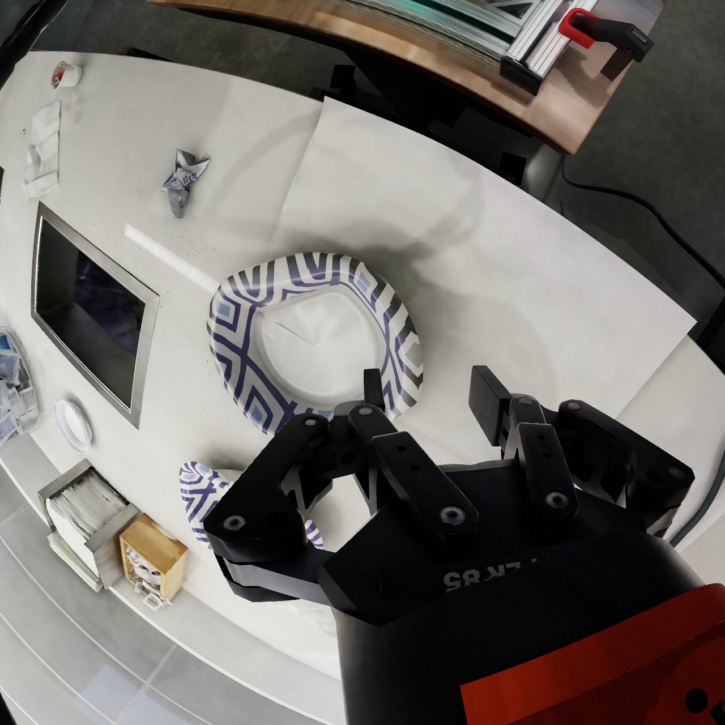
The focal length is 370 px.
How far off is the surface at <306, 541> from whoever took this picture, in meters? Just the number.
0.078
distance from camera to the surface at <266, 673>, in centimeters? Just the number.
47.4
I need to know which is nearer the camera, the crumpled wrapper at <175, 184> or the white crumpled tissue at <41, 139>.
crumpled wrapper
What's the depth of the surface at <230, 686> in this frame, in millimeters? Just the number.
432
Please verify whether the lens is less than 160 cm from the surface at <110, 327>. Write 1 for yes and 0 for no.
1
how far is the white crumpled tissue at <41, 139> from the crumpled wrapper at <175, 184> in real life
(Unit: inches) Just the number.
12.3
